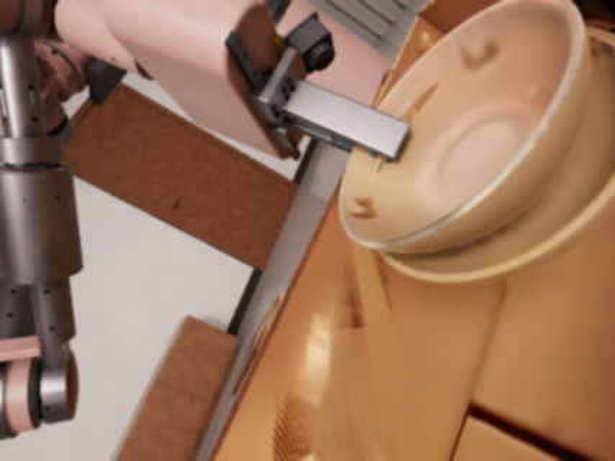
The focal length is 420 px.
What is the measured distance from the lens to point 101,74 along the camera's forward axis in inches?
22.61

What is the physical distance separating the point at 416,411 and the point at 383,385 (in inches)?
1.91

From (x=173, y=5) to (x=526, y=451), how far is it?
44.2cm

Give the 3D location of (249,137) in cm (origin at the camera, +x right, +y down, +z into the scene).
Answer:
(-4.2, -6.7, 30.5)

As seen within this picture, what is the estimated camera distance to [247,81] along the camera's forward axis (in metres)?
0.233

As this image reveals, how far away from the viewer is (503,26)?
20.4 cm

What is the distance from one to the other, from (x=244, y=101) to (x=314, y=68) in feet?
0.196

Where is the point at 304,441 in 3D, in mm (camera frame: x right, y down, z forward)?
(-3, 202, 403)

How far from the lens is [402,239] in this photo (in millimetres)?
169

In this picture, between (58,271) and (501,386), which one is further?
(501,386)

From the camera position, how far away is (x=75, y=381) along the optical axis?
38.6 centimetres

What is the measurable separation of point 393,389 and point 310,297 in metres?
0.133

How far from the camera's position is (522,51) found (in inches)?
7.86

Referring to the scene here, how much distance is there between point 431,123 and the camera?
0.246 meters

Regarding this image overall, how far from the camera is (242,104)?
245 mm

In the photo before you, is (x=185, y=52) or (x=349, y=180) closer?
(x=185, y=52)

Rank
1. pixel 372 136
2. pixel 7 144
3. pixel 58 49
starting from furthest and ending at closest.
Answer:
pixel 58 49 → pixel 7 144 → pixel 372 136
